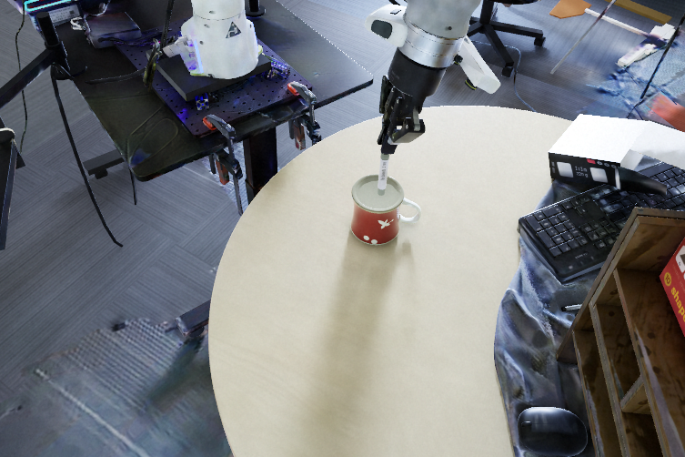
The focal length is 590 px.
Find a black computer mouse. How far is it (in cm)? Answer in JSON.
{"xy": [545, 439], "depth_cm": 81.2}
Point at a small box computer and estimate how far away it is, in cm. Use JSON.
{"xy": [116, 23], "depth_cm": 150.9}
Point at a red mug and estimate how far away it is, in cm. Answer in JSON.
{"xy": [371, 216], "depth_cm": 102.8}
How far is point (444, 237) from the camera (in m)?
1.100
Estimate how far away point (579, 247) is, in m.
1.052
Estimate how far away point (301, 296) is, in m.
0.995
